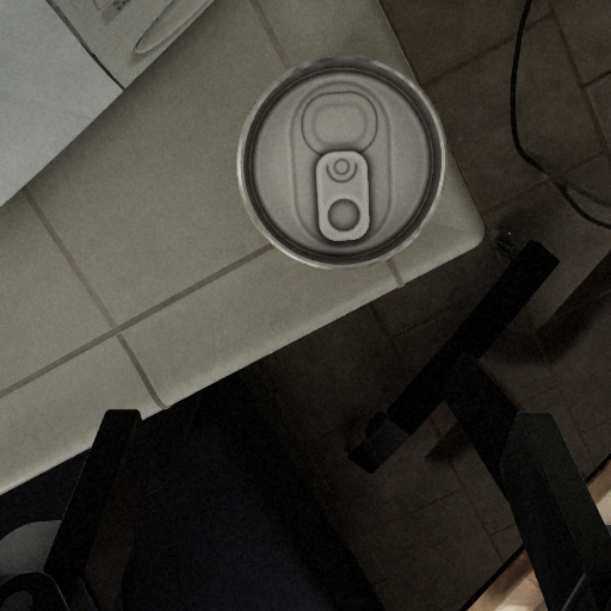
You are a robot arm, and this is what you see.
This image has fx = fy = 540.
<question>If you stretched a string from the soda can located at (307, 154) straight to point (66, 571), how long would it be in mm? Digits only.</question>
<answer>110</answer>
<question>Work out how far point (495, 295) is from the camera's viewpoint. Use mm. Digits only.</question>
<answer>1067</answer>
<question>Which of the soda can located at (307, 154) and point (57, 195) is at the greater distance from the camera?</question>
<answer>point (57, 195)</answer>
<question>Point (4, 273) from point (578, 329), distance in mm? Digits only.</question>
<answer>1273</answer>
